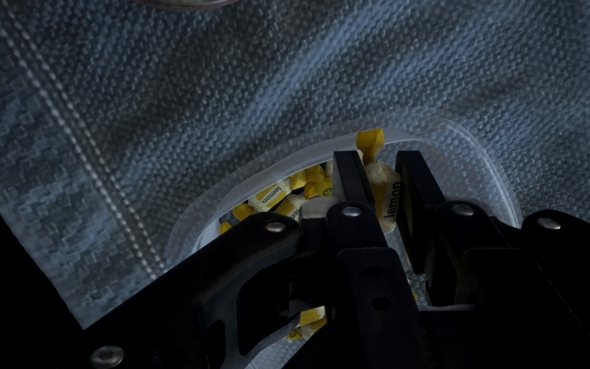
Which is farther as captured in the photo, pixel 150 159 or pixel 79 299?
pixel 79 299

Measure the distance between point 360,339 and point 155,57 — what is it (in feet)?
0.755

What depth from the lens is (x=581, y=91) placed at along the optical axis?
0.308m

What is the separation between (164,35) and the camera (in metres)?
0.277

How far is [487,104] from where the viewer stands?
30.6 cm

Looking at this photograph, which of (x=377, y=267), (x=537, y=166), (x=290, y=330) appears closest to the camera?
(x=377, y=267)

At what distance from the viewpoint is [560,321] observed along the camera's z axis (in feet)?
0.293

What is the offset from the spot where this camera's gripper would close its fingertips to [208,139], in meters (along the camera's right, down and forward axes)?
(-0.071, -0.023, 0.123)

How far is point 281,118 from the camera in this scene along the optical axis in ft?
0.986

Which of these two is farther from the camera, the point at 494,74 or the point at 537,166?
the point at 537,166

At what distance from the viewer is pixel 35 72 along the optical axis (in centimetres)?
27.8

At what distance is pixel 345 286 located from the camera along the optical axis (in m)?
0.097

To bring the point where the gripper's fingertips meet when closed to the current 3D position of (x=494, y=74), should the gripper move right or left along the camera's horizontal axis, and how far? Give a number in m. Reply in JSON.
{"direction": "right", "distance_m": 0.084}

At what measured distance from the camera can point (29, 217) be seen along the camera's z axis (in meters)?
0.307

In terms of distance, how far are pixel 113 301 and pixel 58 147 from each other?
0.102 meters

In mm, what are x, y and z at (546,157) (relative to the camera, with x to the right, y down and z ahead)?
(149, -16, 328)

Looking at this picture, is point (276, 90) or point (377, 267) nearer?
point (377, 267)

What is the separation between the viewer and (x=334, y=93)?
29.8 centimetres

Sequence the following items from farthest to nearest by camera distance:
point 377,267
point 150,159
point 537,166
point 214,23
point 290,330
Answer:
point 537,166, point 150,159, point 214,23, point 290,330, point 377,267

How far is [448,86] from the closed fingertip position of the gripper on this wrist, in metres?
0.151

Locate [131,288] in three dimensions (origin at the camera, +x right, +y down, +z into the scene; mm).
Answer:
(-99, 63, 335)

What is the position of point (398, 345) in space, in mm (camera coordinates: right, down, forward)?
(16, 24, 83)

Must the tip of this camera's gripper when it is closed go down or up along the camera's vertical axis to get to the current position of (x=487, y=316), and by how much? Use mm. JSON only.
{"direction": "down", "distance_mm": 25}

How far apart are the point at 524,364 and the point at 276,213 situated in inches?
2.45

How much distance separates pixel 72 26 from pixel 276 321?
20.5 centimetres

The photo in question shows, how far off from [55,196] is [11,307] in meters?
0.091

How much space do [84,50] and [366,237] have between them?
8.35 inches
